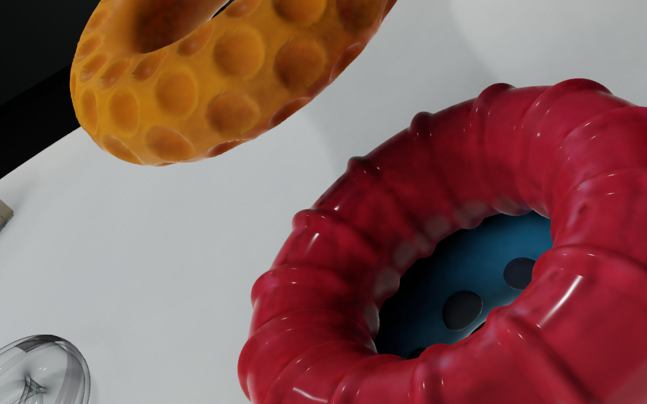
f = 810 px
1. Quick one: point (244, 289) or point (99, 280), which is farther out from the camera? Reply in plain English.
It would be point (99, 280).
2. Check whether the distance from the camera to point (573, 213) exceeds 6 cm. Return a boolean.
true
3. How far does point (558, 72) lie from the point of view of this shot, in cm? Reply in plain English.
Depth: 25.9 cm.
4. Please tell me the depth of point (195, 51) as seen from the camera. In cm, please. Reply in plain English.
Somewhere near 14.9 cm.
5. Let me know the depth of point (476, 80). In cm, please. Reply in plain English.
Somewhere near 28.6 cm.
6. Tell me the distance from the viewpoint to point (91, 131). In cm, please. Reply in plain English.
Somewhere near 16.8 cm.
